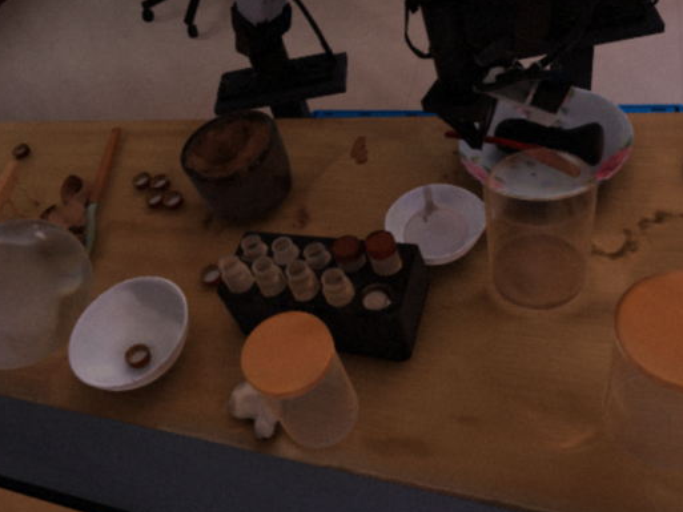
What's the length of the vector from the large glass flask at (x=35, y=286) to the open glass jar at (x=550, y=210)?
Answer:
23.0 inches
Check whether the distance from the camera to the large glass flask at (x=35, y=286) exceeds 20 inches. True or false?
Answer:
True
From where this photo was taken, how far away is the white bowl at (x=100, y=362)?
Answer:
29.4 inches
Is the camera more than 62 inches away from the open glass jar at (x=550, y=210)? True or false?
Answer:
False
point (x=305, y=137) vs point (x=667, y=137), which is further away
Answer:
Point (x=305, y=137)
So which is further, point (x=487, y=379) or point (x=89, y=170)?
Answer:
Point (x=89, y=170)
